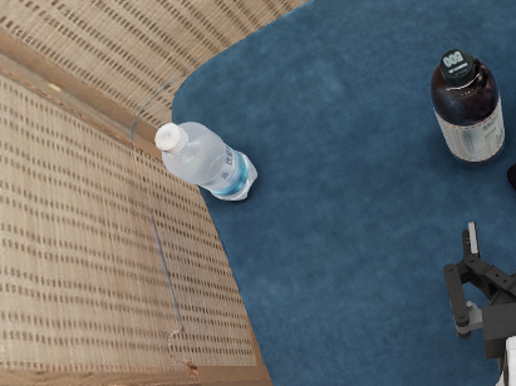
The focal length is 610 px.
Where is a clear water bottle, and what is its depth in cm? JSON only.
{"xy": [197, 158], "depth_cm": 61.6}
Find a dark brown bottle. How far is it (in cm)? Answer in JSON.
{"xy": [482, 120], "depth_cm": 52.2}
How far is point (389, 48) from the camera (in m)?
0.71
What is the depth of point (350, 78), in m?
0.72
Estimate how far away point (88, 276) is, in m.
0.90
